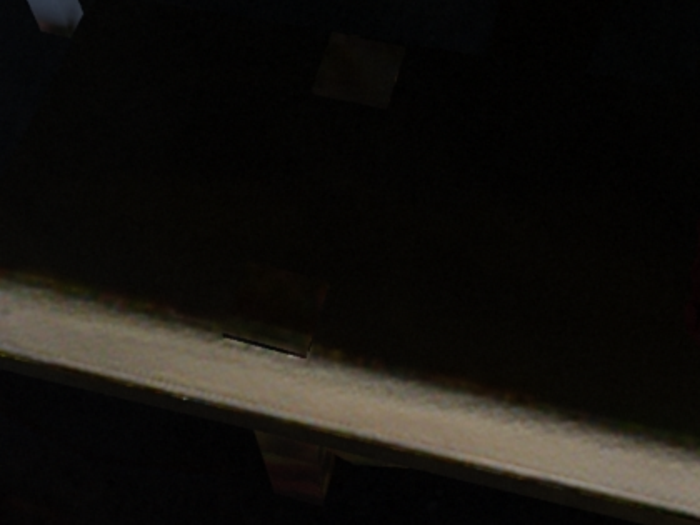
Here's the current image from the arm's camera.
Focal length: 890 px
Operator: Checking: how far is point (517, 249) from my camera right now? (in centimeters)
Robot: 50.7
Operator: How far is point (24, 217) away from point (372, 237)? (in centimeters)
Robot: 20.7
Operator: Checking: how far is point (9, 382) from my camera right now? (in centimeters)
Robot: 89.9
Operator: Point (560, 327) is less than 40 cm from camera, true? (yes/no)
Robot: No
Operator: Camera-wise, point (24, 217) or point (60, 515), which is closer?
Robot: point (24, 217)
